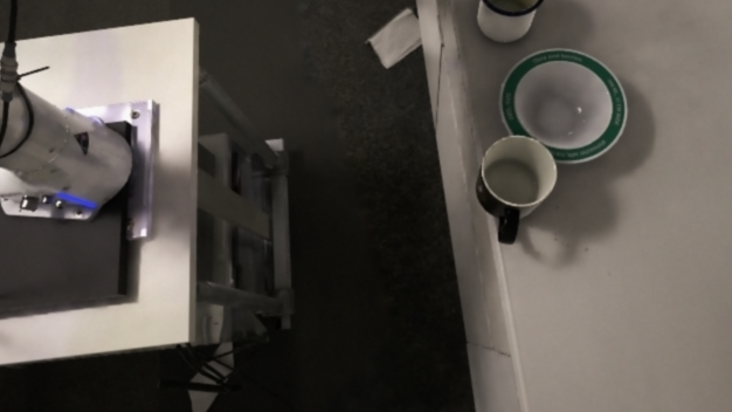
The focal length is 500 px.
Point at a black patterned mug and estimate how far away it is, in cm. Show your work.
Location: (517, 182)
Edges: (488, 212), (540, 142)
Span in the image = √((540 - 488)² + (212 - 142)²) = 87 px
Actual span ≈ 11.6 cm
Depth = focal length × actual span / span in the image = 500 × 11.6 / 87 = 66.7 cm
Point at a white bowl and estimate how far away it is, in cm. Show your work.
Location: (575, 101)
Edges: (509, 71), (620, 136)
Span in the image = √((620 - 509)² + (136 - 71)²) = 129 px
Actual span ≈ 16.8 cm
Depth = focal length × actual span / span in the image = 500 × 16.8 / 129 = 65.1 cm
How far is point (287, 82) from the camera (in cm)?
176.8
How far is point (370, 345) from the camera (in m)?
1.489
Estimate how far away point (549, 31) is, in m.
0.763
